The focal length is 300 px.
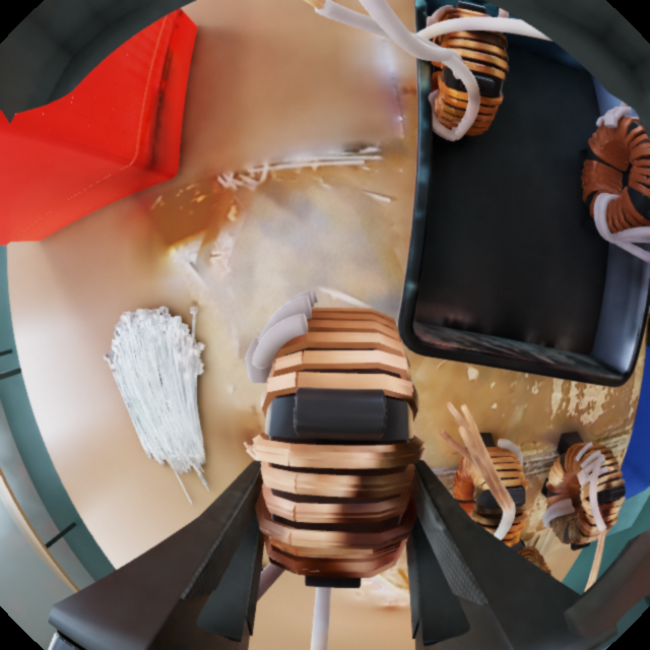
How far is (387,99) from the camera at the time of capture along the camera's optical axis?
0.753 feet

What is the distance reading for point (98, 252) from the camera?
1.091 feet

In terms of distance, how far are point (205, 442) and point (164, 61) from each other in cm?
48.1

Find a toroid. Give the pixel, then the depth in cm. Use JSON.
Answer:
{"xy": [326, 505], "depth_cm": 6.4}

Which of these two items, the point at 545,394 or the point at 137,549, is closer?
the point at 545,394

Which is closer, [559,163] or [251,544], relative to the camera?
[251,544]

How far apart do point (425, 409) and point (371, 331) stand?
217mm

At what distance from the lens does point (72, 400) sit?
40.8 centimetres

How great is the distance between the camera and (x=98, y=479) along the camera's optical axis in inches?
17.34

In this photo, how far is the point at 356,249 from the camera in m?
0.263

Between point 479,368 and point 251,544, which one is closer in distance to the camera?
point 251,544

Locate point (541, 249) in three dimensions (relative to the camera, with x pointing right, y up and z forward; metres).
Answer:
(0.204, 0.071, 0.220)

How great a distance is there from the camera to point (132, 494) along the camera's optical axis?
413 millimetres

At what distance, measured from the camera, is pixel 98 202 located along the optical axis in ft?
0.969

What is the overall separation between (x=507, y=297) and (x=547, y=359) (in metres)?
0.069

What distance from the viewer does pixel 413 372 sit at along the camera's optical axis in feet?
0.888

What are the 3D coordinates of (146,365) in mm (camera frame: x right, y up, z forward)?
(-212, -48, 307)

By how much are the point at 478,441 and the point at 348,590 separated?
480mm
